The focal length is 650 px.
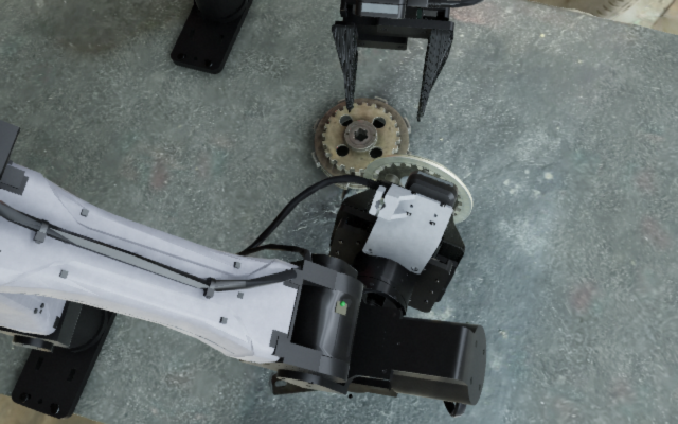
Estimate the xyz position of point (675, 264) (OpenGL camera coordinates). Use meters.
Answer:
(0.359, -0.056, -0.689)

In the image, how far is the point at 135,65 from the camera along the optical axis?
2.747 feet

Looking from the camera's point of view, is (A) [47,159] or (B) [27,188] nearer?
(B) [27,188]

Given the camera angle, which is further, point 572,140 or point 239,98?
point 239,98

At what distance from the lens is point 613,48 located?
0.786m

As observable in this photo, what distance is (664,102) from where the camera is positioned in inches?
29.73

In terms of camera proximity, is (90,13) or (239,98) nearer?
(239,98)

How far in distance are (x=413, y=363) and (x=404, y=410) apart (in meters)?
0.244

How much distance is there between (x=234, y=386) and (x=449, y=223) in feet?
0.954

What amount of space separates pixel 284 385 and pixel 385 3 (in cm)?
39.5

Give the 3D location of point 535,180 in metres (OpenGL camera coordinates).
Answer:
(0.224, 0.036, -0.735)

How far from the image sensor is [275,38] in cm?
83.3

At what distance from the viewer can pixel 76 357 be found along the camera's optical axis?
69.9cm

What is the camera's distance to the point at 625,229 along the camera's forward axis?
707 mm

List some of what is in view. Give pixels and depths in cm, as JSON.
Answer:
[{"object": "round metal clutch component", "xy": [317, 141], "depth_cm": 75.6}, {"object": "clutch hub", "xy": [351, 161], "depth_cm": 73.5}]

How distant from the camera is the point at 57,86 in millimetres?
836

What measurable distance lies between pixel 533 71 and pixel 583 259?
0.783ft

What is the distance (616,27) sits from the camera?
2.611 ft
